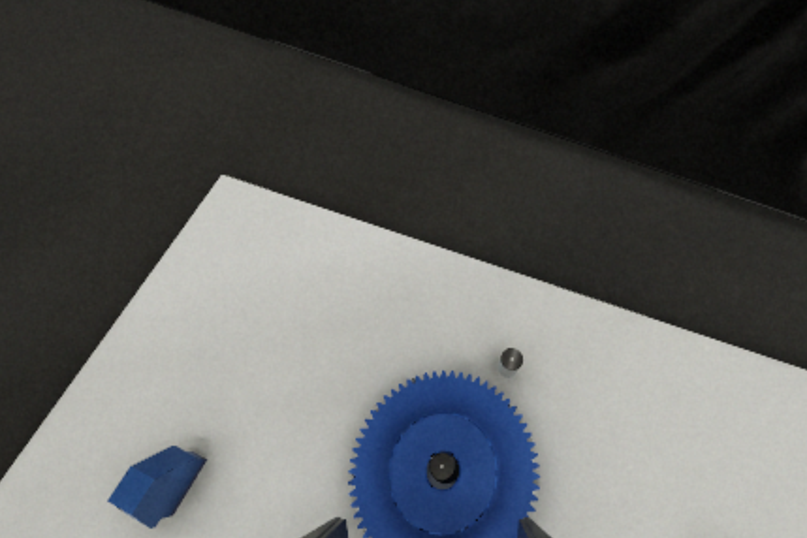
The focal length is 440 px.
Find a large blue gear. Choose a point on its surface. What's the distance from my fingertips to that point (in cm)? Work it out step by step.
Where the fingertips would meet: at (433, 531), depth: about 11.0 cm
Large blue gear: at (484, 486), depth: about 13.2 cm
Ahead = object depth - fingertip depth = 13.2 - 11.0 = 2.2 cm
Right of the fingertips: about 1.4 cm
Down from the fingertips: about 0.2 cm
Distance = sqrt(ahead^2 + right^2 + down^2) = sqrt(2.2^2 + 1.4^2 + 0.2^2) = 2.6 cm
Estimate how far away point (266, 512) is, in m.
0.147
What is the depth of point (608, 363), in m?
0.168
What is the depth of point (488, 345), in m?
0.171
